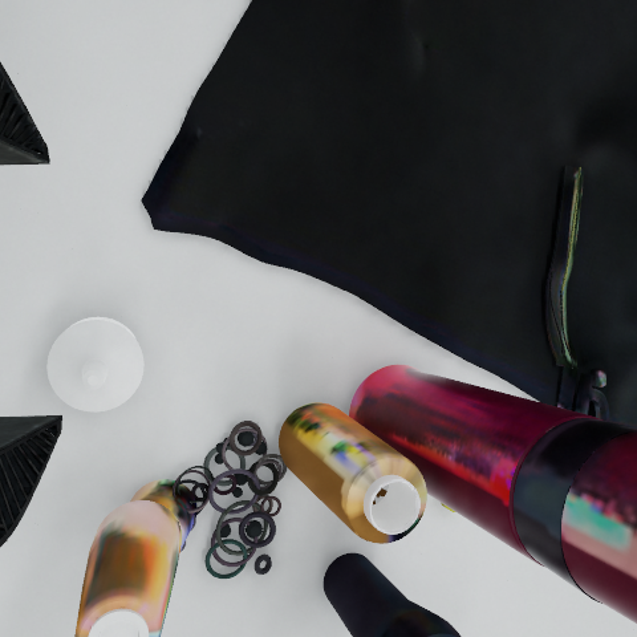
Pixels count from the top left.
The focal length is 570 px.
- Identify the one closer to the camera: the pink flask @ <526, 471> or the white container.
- the pink flask
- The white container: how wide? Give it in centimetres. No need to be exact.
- 5 centimeters
